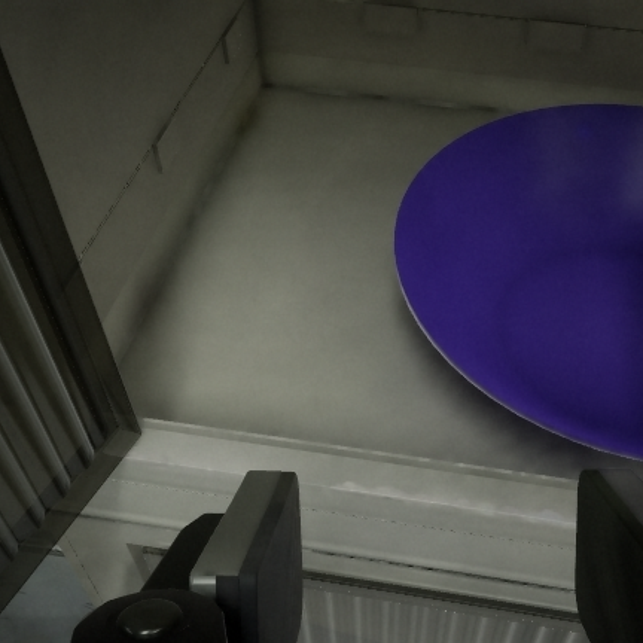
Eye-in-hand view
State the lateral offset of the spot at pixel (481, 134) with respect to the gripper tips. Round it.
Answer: right: 3 cm
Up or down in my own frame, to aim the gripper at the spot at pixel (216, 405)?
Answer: down
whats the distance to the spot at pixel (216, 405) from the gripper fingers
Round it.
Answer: ~23 cm
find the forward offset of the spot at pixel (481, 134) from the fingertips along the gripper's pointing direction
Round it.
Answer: ~27 cm
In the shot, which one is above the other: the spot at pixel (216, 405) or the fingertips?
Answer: the spot at pixel (216, 405)
